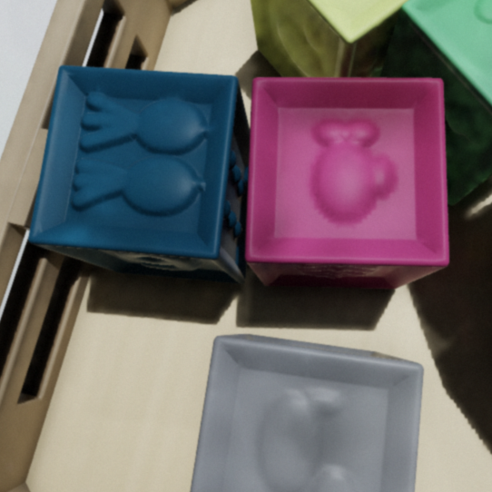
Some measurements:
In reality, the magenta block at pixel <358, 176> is 5 cm wide.
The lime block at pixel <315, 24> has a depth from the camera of 12 cm.
